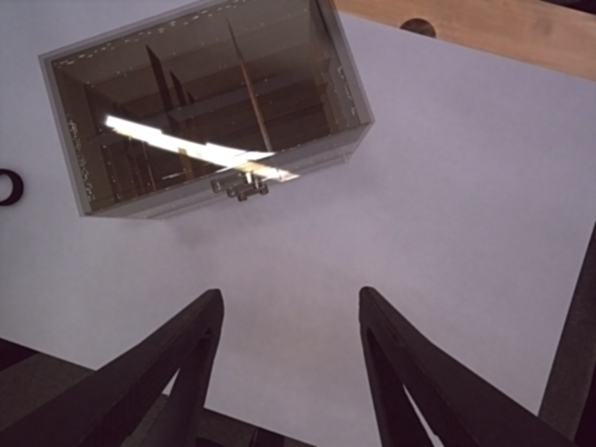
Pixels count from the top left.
What is the forward (approach-axis) distance from the jaw tips to the black ring?
Answer: approx. 0.191m
Distance between end-effector fingertips and the clear brown box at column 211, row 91?
Answer: approx. 0.163m
What distance is the point at column 165, row 254 from the camera at?
Answer: approx. 0.273m
